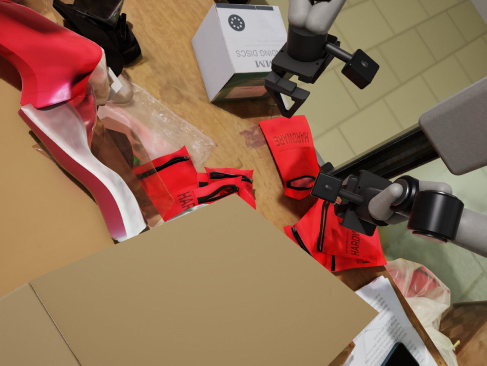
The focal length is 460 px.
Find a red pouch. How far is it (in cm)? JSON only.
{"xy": [301, 162], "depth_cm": 101.6}
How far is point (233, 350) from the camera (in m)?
0.40
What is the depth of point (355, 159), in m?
1.46
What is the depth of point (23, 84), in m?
0.62
